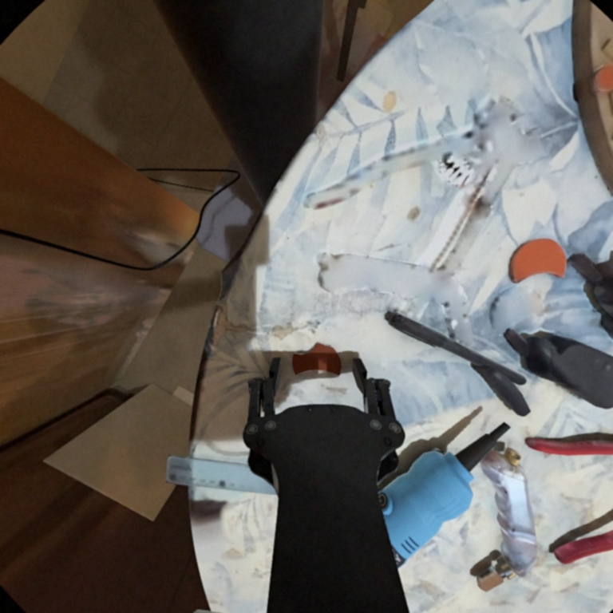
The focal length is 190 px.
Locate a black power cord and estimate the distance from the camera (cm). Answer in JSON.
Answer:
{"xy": [196, 231], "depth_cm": 37.3}

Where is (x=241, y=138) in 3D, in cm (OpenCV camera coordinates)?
(-7.4, -19.1, 21.8)

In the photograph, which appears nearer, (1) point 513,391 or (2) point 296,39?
(2) point 296,39

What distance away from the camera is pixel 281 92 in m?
0.169

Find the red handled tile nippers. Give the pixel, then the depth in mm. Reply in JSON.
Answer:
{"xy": [537, 444], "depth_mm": 195}

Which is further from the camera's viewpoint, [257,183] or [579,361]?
[257,183]

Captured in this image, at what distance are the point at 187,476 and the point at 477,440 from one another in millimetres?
290

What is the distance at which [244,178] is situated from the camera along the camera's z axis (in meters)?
0.661

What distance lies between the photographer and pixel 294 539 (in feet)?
0.227

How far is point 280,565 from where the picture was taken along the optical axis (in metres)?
0.064

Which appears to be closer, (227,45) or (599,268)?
(227,45)

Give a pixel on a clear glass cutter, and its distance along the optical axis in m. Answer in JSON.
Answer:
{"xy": [492, 464], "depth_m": 0.189}

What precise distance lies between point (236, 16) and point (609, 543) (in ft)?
1.819

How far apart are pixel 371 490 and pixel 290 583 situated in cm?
4.0

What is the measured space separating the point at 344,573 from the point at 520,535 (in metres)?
0.283

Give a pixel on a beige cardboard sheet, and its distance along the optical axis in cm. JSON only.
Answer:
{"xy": [136, 466], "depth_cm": 70.7}

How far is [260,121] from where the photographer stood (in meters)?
0.191

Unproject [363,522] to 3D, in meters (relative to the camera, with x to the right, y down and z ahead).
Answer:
(0.022, 0.082, 0.073)

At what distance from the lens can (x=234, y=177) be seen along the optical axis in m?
0.661

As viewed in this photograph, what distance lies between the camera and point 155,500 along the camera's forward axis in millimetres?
663

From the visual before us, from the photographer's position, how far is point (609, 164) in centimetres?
16.7
